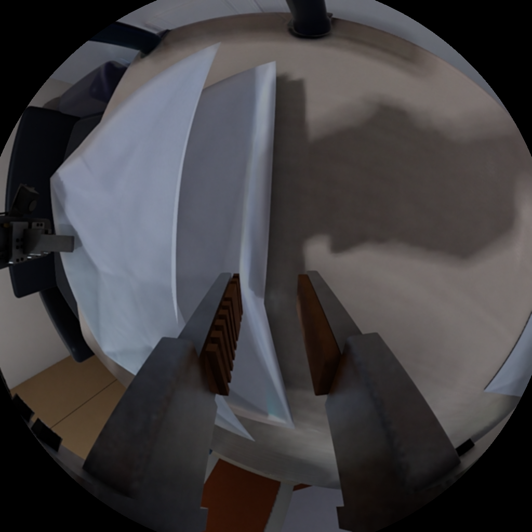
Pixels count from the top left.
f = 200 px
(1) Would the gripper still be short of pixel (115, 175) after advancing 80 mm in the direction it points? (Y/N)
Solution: N.
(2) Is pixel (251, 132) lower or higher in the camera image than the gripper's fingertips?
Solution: Higher.
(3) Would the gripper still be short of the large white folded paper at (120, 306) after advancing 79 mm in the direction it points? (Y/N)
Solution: N.
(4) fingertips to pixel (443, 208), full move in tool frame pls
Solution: Right 99 mm; up 37 mm; forward 22 mm.
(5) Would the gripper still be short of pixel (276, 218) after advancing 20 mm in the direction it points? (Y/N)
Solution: Y.
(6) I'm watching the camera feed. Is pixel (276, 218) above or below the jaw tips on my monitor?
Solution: Above.
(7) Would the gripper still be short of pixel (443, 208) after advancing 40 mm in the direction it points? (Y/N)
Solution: N.
